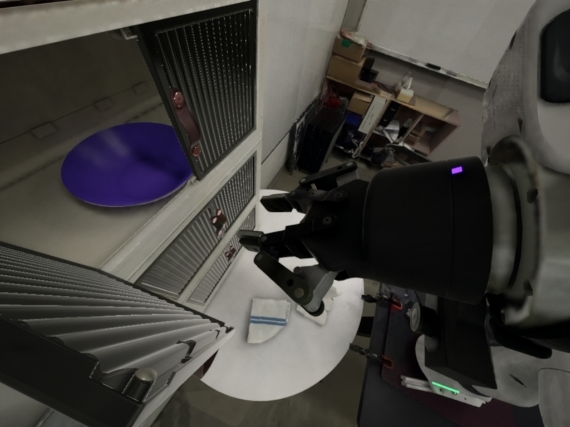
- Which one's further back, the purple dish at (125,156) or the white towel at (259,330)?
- The white towel is further away.
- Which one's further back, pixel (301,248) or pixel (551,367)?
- Pixel (551,367) is further away.
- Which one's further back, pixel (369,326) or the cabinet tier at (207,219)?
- Pixel (369,326) is further away.
